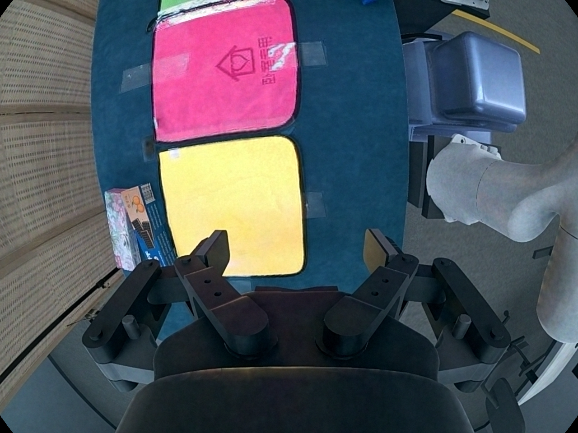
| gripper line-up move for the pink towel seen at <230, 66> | 12.3 cm left, 20.7 cm up |
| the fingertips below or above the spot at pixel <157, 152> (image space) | Below |
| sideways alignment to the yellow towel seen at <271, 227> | 4.8 cm left |
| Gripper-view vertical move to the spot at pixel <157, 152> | Up |
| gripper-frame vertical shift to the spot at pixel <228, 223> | 10.5 cm down |
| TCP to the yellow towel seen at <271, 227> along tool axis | 30.6 cm |
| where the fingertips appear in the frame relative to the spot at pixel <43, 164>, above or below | Below |
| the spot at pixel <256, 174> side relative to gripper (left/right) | Left |
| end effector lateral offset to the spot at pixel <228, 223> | 13.5 cm left |
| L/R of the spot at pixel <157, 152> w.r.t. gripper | Left |
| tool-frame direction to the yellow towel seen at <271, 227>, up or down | Down |
